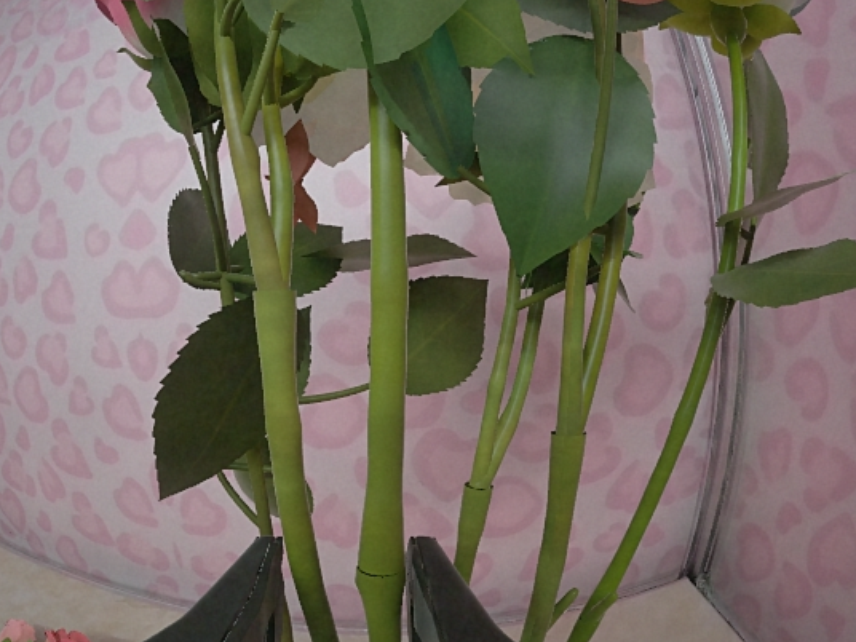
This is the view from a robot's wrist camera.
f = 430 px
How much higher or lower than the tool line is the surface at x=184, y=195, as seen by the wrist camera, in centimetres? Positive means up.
7.2
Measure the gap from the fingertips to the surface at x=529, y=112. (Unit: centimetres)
9.5
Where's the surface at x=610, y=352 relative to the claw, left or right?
right
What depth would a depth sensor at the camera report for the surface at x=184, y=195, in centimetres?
11.5
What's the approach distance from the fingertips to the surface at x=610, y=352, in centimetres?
26.9
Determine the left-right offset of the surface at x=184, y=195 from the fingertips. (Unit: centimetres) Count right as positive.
-4.8
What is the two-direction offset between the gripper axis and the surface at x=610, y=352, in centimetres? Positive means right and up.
(23.0, -7.1)
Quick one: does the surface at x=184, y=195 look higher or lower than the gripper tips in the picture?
higher
